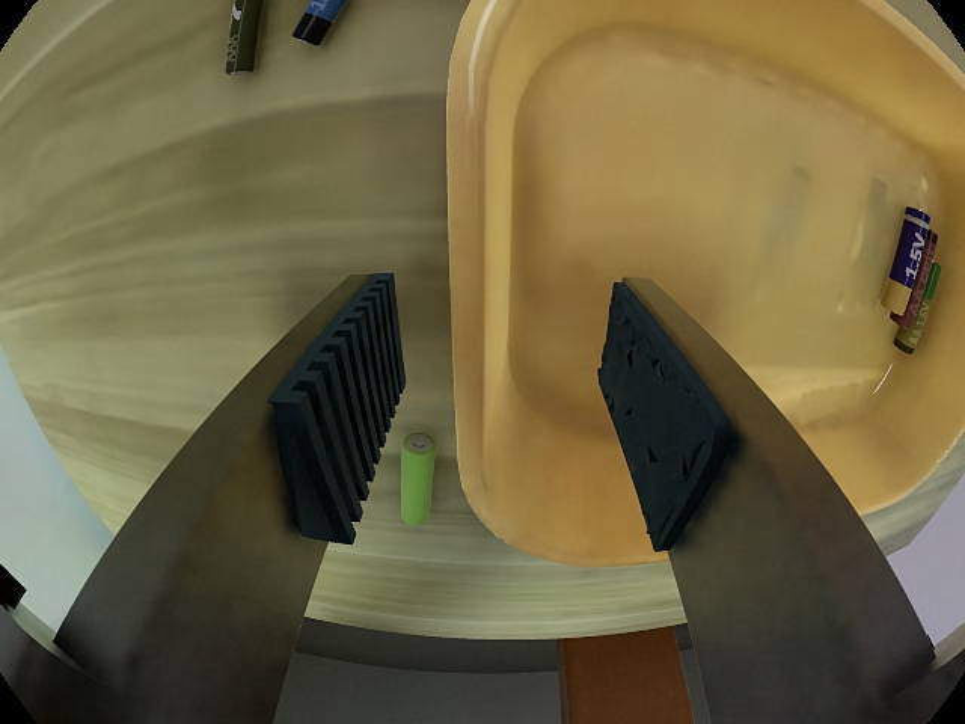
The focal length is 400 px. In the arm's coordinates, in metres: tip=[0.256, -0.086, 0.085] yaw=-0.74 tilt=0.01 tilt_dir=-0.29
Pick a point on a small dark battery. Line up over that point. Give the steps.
Small dark battery: pixel (246, 46)
Going straight down, the gripper lands at: (499, 293)
Offset right in the image ≈ -0.079 m
Offset up in the image ≈ 0.079 m
Image right, in the arm's axes = (cos(yaw), sin(yaw)) = (cos(-0.74), sin(-0.74)) = (0.738, -0.674)
Image up, in the arm's axes = (-sin(yaw), cos(yaw)) = (0.674, 0.738)
Move = offset right × image right + offset up × image up = -0.079 × (0.738, -0.674) + 0.079 × (0.674, 0.738) = (-0.005, 0.112) m
Target = tip + move = (0.256, -0.086) + (-0.005, 0.112) = (0.251, 0.026) m
Length of the move = √((-0.005)² + 0.112²) = 0.112 m
Already lined up (within 0.02 m)? 0.112 ≥ 0.02, so no
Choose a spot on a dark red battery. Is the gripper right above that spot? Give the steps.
Dark red battery: pixel (917, 291)
Going straight down, the gripper lands at: (499, 293)
Offset right in the image ≈ 0.199 m
Offset up in the image ≈ 0.008 m
Image right, in the arm's axes = (cos(yaw), sin(yaw)) = (cos(-0.74), sin(-0.74)) = (0.738, -0.674)
Image up, in the arm's axes = (-sin(yaw), cos(yaw)) = (0.674, 0.738)
Move = offset right × image right + offset up × image up = 0.199 × (0.738, -0.674) + 0.008 × (0.674, 0.738) = (0.152, -0.128) m
Target = tip + move = (0.256, -0.086) + (0.152, -0.128) = (0.408, -0.214) m
Length of the move = √(0.152² + (-0.128)²) = 0.199 m
Lined up (within 0.02 m)? 0.199 ≥ 0.02, so no
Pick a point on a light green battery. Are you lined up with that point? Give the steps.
Light green battery: pixel (422, 466)
Going straight down, the gripper lands at: (499, 293)
Offset right in the image ≈ -0.031 m
Offset up in the image ≈ -0.083 m
Image right, in the arm's axes = (cos(yaw), sin(yaw)) = (cos(-0.74), sin(-0.74)) = (0.738, -0.674)
Image up, in the arm's axes = (-sin(yaw), cos(yaw)) = (0.674, 0.738)
Move = offset right × image right + offset up × image up = -0.031 × (0.738, -0.674) + (-0.083) × (0.674, 0.738) = (-0.079, -0.040) m
Target = tip + move = (0.256, -0.086) + (-0.079, -0.040) = (0.177, -0.126) m
Length of the move = √((-0.079)² + (-0.040)²) = 0.089 m
Lined up (within 0.02 m)? 0.089 ≥ 0.02, so no
